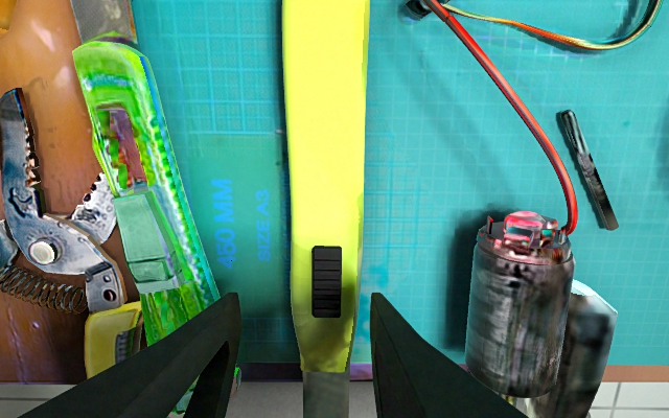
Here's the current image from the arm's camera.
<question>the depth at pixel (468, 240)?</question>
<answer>5.5 inches</answer>
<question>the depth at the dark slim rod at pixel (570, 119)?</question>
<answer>4.9 inches</answer>
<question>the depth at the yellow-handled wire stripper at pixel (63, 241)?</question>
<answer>5.2 inches</answer>
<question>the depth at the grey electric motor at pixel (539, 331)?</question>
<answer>4.5 inches</answer>
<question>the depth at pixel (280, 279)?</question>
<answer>5.6 inches</answer>
